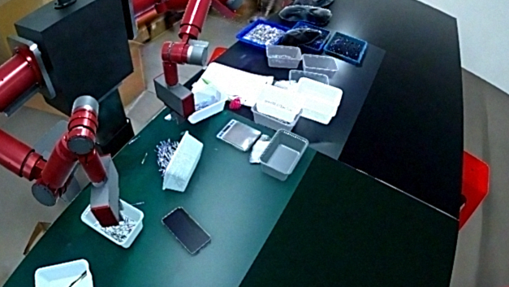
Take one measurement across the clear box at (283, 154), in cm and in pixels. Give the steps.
True size ~ 11.5 cm
Opposite edges: (267, 144), (296, 162)
Apparent size = sqrt((296 - 267)**2 + (162 - 144)**2) = 34 px
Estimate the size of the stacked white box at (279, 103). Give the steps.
True size ~ 17.6 cm
Opposite edges: (255, 95), (299, 110)
Apparent size = sqrt((299 - 255)**2 + (110 - 95)**2) = 46 px
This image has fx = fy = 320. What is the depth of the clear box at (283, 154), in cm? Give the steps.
Depth = focal length * true size / apparent size = 320 * 11.5 / 34 = 108.2 cm
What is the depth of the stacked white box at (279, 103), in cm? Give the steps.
Depth = focal length * true size / apparent size = 320 * 17.6 / 46 = 122.4 cm
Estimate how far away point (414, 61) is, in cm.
166.2
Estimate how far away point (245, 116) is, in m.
1.207
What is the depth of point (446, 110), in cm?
140.3
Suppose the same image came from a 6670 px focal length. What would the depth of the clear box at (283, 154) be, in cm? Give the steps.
Depth = focal length * true size / apparent size = 6670 * 11.5 / 34 = 2256.0 cm
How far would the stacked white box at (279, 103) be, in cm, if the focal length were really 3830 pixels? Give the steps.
Depth = focal length * true size / apparent size = 3830 * 17.6 / 46 = 1465.4 cm
